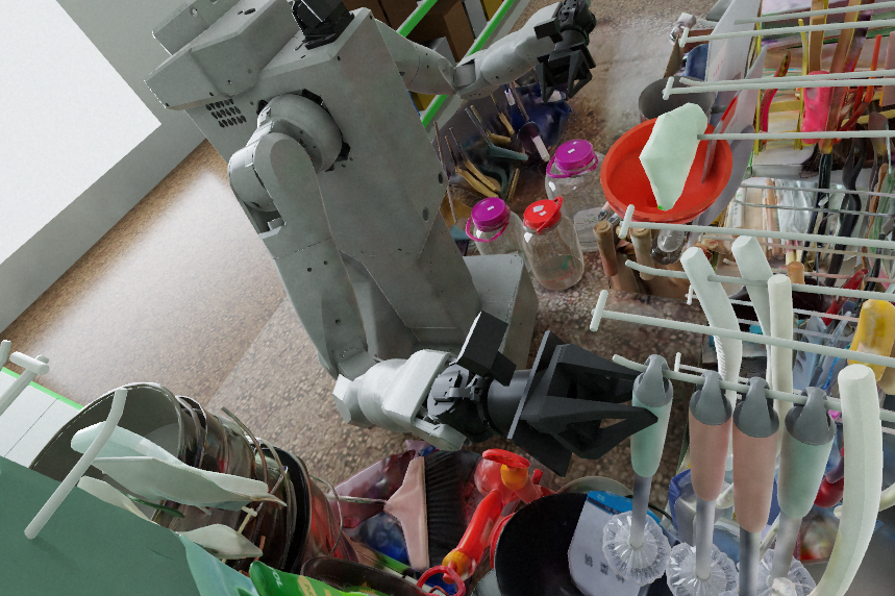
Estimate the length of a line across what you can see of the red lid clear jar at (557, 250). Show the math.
True size ≈ 17.4 cm
Opposite edges: (527, 259), (580, 244)
Size in pixels = √((580 − 527)² + (259 − 244)²) = 55 px
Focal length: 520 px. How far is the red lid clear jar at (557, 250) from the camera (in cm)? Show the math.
Depth = focal length × true size ÷ size in pixels = 520 × 17.4 ÷ 55 = 164.5 cm
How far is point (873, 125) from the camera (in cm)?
83.0
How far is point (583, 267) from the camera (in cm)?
174.4
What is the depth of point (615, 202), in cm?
50.6
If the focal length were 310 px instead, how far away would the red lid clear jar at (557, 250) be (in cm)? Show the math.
Depth = focal length × true size ÷ size in pixels = 310 × 17.4 ÷ 55 = 98.1 cm
